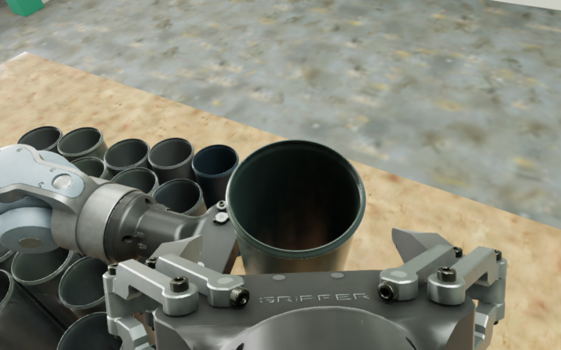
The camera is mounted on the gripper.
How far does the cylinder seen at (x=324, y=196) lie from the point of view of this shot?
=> That's 320 mm.
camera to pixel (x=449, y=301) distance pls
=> Maybe 112 mm.
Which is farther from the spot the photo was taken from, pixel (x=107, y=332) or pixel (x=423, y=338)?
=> Pixel (x=107, y=332) sits farther back.
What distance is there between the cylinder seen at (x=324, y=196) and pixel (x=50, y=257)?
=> Around 566 mm, point to point.
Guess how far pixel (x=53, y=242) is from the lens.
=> 393 mm from the camera.
